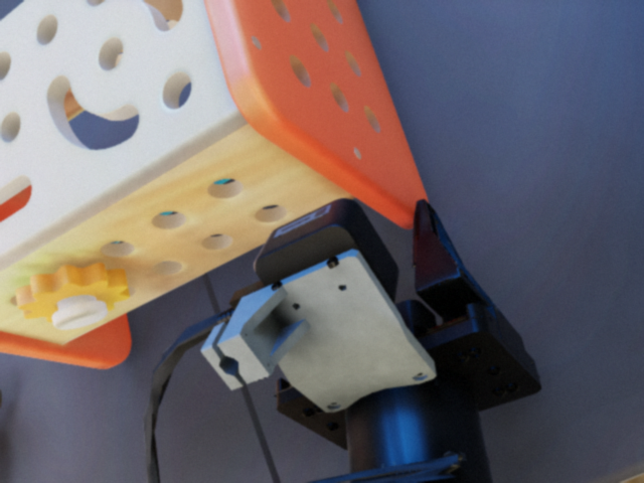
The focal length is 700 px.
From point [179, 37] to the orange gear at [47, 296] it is 0.141 m.
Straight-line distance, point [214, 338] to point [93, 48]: 0.154 m.
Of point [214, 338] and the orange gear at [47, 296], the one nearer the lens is point [214, 338].
